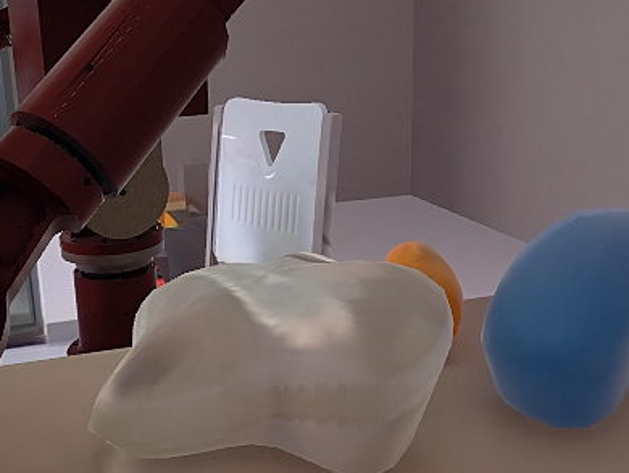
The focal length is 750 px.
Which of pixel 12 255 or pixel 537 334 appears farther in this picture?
pixel 12 255

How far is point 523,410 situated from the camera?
0.214 m

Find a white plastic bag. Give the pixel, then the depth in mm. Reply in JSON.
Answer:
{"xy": [212, 339], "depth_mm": 197}

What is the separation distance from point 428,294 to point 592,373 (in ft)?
0.146

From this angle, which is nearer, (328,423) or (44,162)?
(328,423)

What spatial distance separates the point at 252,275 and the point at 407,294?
1.88 inches

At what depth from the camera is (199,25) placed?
1.414 feet

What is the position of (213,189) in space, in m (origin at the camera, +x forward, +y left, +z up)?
(1.825, 0.247, 0.114)

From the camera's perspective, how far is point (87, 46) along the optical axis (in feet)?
1.338

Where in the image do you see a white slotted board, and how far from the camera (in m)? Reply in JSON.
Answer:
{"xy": [242, 228], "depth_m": 1.793}

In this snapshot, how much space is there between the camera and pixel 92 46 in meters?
0.407

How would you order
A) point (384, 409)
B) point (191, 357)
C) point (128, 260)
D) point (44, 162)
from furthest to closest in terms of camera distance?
point (128, 260), point (44, 162), point (191, 357), point (384, 409)

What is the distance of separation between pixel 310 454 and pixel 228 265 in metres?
0.076

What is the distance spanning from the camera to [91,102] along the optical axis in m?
0.391

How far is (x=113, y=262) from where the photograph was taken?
84.4cm

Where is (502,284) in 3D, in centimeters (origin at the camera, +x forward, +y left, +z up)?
(22.7, -5.5, -1.4)

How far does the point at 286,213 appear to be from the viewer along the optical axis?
5.571 ft

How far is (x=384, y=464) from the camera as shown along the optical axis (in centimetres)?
18.6

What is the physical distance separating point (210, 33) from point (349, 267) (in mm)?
262
